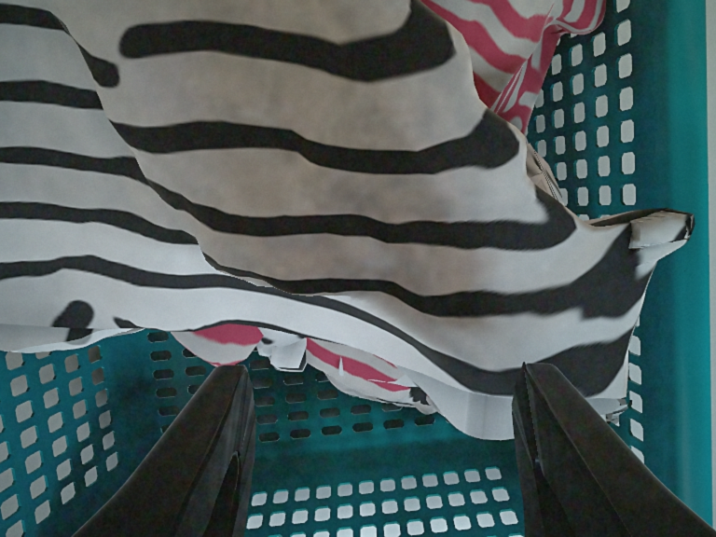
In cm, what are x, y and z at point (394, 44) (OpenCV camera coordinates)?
(0.6, -3.4, 8.2)

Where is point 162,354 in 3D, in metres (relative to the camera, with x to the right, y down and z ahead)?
(-0.098, 0.043, 0.279)

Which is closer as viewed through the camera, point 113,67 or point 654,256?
point 113,67

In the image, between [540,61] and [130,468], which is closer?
[540,61]

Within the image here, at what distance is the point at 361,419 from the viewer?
0.907 feet

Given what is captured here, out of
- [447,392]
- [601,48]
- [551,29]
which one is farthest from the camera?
[601,48]

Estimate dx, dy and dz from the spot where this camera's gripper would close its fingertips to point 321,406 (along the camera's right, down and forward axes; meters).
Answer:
(-0.024, 0.047, 0.173)

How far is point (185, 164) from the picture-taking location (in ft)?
0.348

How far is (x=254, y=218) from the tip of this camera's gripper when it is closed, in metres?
0.043

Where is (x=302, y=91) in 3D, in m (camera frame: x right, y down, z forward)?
(-0.009, -0.029, 0.090)

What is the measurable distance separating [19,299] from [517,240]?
0.140 meters

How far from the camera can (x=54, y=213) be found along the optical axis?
149 millimetres

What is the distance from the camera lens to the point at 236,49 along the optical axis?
0.295 ft

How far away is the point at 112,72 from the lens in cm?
9.6

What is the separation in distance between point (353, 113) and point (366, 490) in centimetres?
24.5

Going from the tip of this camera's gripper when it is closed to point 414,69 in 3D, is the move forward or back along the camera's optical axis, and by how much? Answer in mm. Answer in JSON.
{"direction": "back", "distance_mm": 19}

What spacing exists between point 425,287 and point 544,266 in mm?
27

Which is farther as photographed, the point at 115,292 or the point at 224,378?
the point at 115,292

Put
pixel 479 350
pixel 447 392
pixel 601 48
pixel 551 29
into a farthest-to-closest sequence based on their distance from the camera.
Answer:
1. pixel 601 48
2. pixel 551 29
3. pixel 447 392
4. pixel 479 350

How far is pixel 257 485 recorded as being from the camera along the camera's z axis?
0.271 meters

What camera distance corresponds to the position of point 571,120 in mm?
206

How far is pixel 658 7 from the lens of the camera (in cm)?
15.6

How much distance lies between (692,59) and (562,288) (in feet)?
0.294

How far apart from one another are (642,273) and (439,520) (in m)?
0.212

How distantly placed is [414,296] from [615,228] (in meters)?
0.049

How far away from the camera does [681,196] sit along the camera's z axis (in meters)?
0.158

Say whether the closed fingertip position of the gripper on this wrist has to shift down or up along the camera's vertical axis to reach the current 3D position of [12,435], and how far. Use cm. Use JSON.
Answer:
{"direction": "down", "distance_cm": 4.0}
